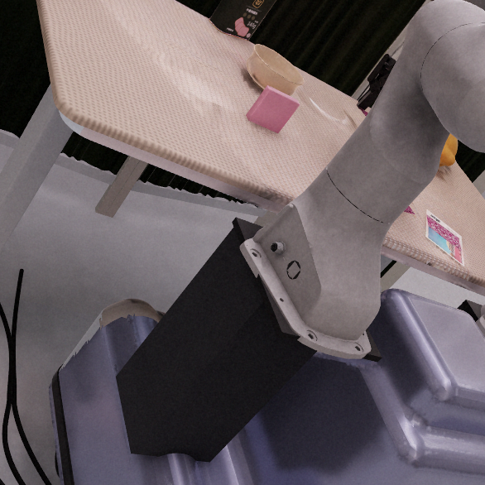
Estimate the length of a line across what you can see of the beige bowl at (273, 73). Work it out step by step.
Physical span ≈ 10.8 cm
Edge pixels: (249, 56), (295, 90)
Span in pixels = √((295 − 249)² + (90 − 56)²) = 57 px
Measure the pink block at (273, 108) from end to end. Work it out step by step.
Physical span ≈ 6.8 cm
Edge pixels: (261, 125), (284, 93)
Span in pixels = √((284 − 261)² + (125 − 93)²) = 39 px
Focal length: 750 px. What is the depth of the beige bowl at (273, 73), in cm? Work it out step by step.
Distance = focal length × physical span / span in pixels = 750 × 10.8 / 57 = 142.1 cm
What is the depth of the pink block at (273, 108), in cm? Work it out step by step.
Distance = focal length × physical span / span in pixels = 750 × 6.8 / 39 = 130.8 cm
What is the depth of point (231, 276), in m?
1.00
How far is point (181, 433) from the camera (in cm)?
108.7
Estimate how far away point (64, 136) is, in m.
1.31
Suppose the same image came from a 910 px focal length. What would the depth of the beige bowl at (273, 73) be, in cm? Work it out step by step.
Distance = focal length × physical span / span in pixels = 910 × 10.8 / 57 = 172.4 cm
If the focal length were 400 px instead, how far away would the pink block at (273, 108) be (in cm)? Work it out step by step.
Distance = focal length × physical span / span in pixels = 400 × 6.8 / 39 = 69.7 cm
